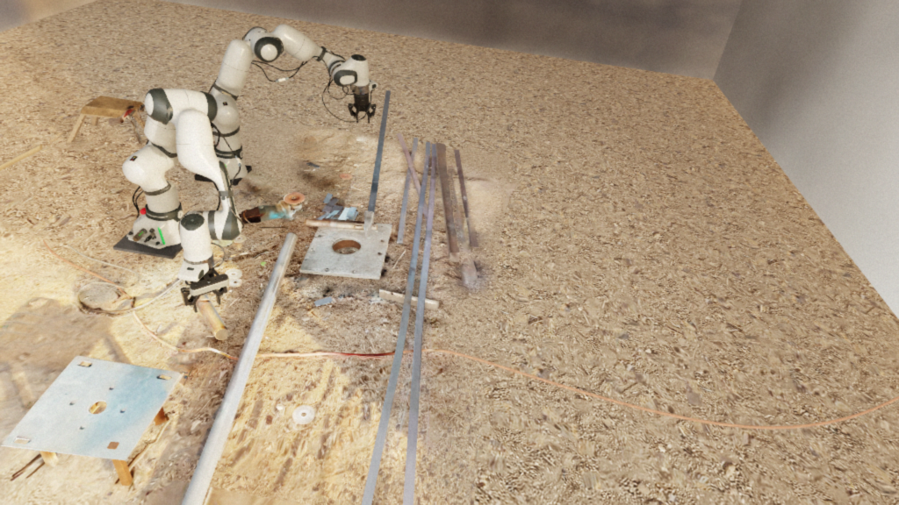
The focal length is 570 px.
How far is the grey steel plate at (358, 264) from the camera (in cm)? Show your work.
Real size ≈ 30.3 cm
Edge pixels: (310, 245), (386, 251)
Size in the image = √((386 − 310)² + (251 − 245)²) = 76 px
Depth = focal length × real size / size in the image = 570 × 30.3 / 76 = 227.2 cm
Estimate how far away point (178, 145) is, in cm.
179.6
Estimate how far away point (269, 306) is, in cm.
201.4
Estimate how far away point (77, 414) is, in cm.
146.4
